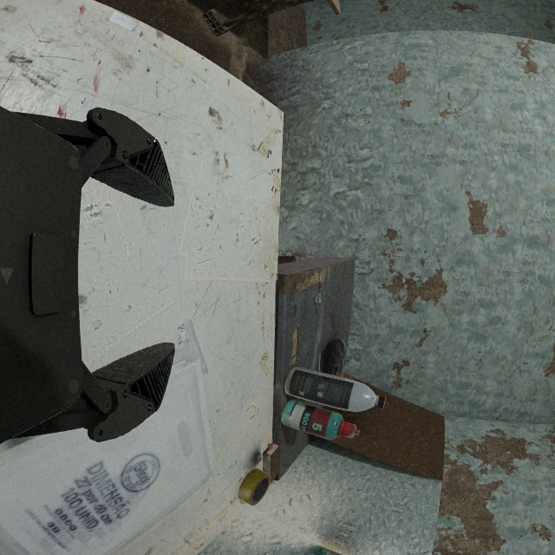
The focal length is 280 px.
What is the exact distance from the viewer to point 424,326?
3.910 feet

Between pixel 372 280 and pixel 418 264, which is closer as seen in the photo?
pixel 418 264

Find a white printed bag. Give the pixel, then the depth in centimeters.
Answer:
(153, 521), 32.7 centimeters

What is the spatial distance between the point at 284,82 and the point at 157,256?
1555mm

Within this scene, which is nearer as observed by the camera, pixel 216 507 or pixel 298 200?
pixel 216 507

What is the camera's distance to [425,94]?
1.033 metres

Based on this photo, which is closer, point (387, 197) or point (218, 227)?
point (218, 227)

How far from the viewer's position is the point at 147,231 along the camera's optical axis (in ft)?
1.211

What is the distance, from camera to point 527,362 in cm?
91.5

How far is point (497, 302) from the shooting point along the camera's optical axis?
0.997m

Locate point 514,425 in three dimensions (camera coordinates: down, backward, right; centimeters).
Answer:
(77.3, -91.8, 123.9)

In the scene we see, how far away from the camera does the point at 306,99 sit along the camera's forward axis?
1.353m

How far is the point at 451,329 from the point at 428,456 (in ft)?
1.949

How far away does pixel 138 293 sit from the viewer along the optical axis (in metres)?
0.365

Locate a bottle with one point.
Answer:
[318, 420]

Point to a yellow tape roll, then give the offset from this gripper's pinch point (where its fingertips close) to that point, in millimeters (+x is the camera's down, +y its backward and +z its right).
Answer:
[251,486], offset (603, -441, -3)

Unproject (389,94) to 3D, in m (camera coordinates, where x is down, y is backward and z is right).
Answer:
(-0.942, -1.124, 0.577)

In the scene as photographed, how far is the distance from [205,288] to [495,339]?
130.8 cm

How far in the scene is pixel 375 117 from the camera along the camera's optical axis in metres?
1.187

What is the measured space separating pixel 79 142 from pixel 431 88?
5.070 ft
